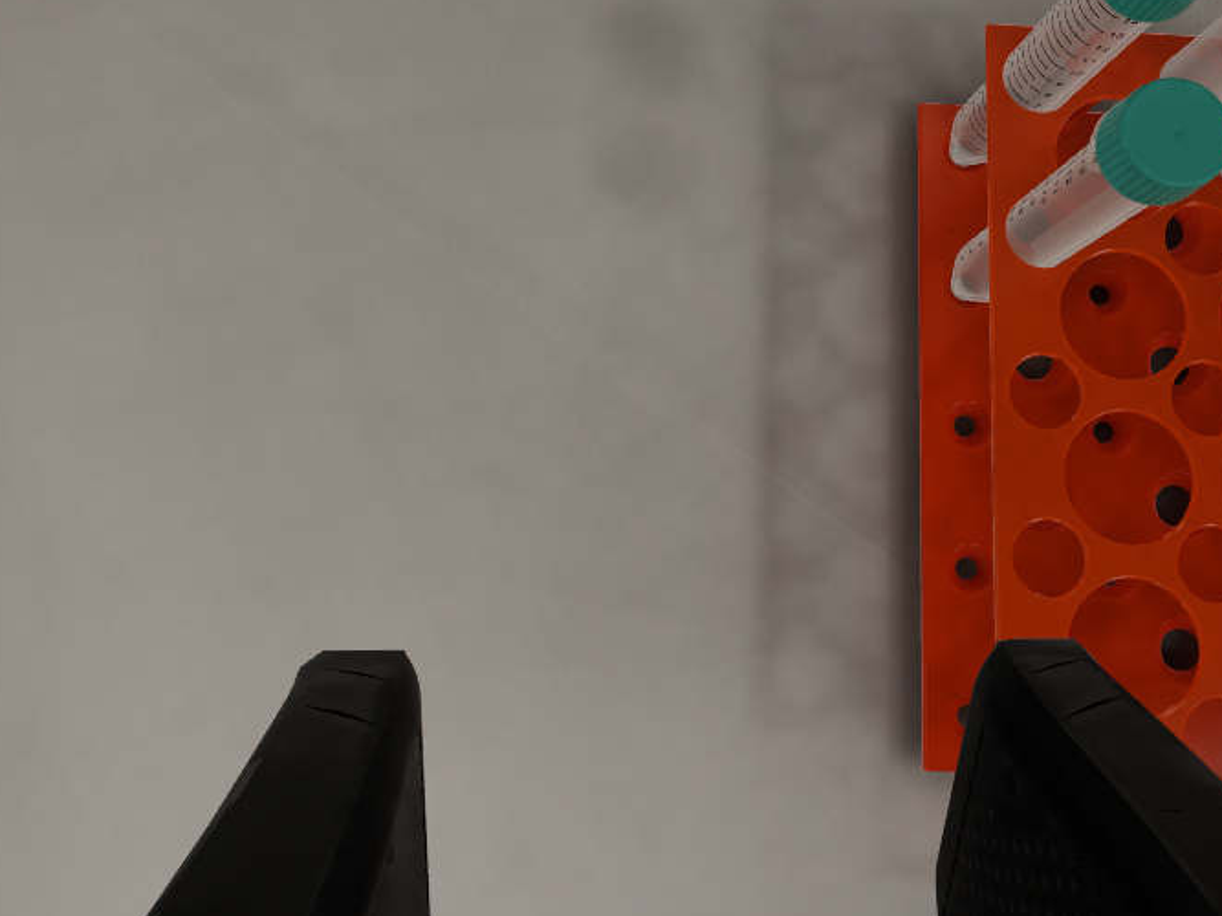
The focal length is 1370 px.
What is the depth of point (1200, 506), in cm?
29.8
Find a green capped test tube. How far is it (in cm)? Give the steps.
Pixel: (1059, 37)
Opposite edges: (1040, 22), (1094, 74)
Size in the image = √((1094 - 1040)² + (74 - 22)²) = 75 px
Real size ≈ 1.6 cm
Distance from the camera = focal length × real size / size in the image = 1370 × 1.6 / 75 = 29.2 cm
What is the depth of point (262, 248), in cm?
35.5
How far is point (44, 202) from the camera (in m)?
0.35
